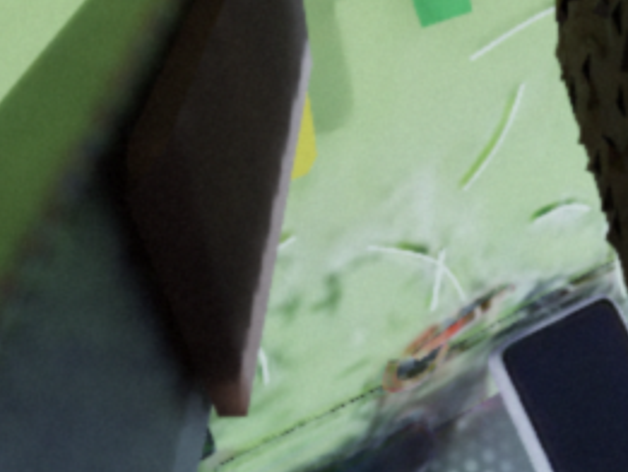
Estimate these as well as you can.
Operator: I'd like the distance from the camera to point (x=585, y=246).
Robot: Roughly 345 mm
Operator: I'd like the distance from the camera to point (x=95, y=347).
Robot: Roughly 39 mm
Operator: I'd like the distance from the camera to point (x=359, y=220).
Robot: Roughly 245 mm
